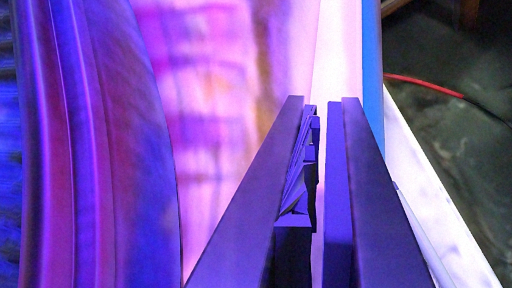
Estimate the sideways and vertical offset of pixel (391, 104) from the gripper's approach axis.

You'd move 4.6 centimetres right and 4.8 centimetres down.

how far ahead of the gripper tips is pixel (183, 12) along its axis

Roughly 1.5 centimetres.

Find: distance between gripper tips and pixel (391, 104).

18.5 centimetres away.

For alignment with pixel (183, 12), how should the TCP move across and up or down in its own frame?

Move the gripper 3.5 centimetres left and 2.7 centimetres up.

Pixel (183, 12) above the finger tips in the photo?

Yes.

